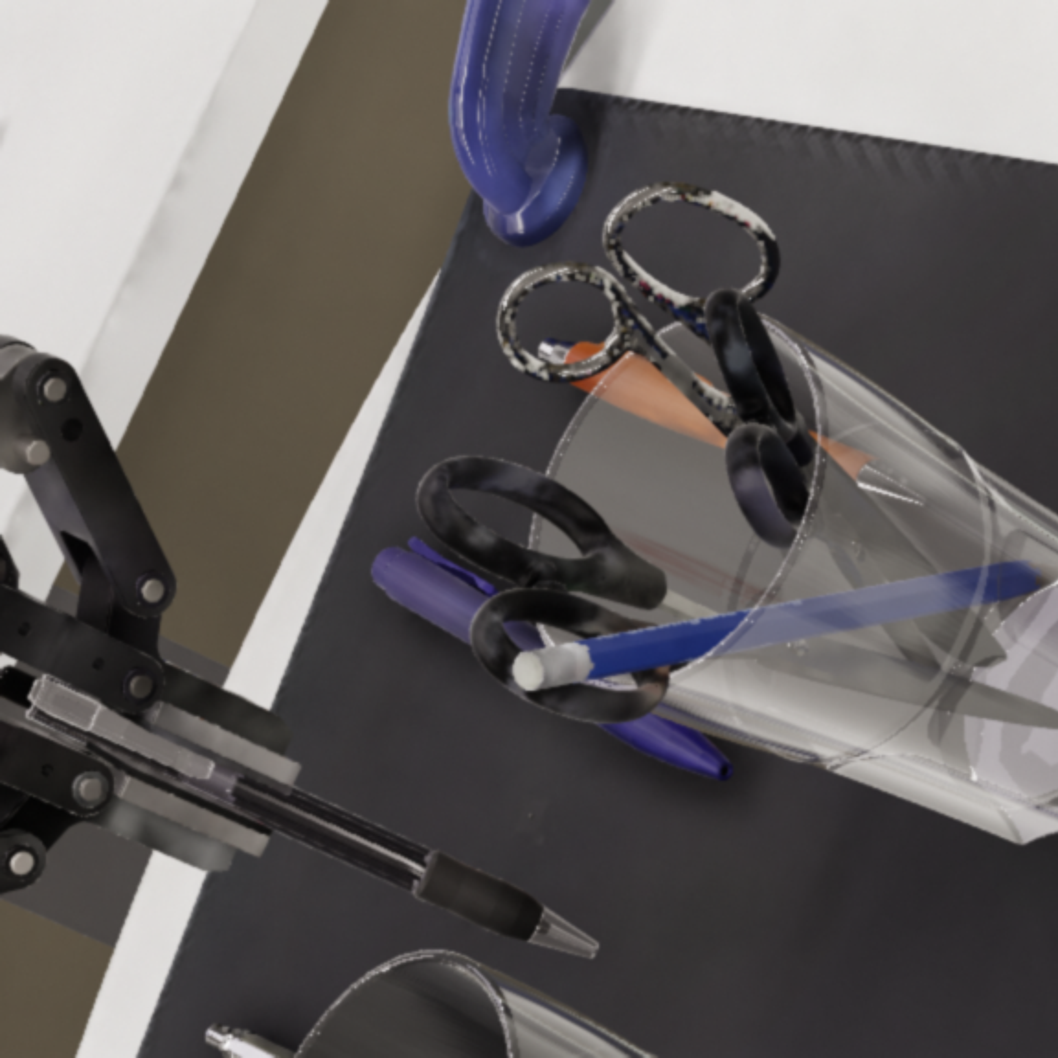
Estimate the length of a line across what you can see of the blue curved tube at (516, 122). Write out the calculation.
Physical span ≈ 2.9 cm
Edge pixels: (448, 121), (576, 124)
Apparent span = sqrt((576 - 448)^2 + (124 - 121)^2) = 128 px
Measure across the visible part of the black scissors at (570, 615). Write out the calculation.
Physical span ≈ 6.0 cm
Edge pixels: (418, 487), (664, 695)
Apparent span = sqrt((664 - 418)^2 + (695 - 487)^2) = 322 px
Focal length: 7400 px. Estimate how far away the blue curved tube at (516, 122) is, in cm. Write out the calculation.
Depth = focal length * physical span / apparent span = 7400 * 2.9 / 128 = 167.7 cm
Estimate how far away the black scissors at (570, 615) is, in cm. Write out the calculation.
Depth = focal length * physical span / apparent span = 7400 * 6.0 / 322 = 137.9 cm
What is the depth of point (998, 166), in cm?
155.6
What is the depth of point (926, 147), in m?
1.57
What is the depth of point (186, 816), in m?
1.47
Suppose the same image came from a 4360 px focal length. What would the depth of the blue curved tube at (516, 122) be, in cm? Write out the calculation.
Depth = focal length * physical span / apparent span = 4360 * 2.9 / 128 = 98.8 cm
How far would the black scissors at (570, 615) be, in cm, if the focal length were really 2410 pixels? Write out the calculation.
Depth = focal length * physical span / apparent span = 2410 * 6.0 / 322 = 44.9 cm
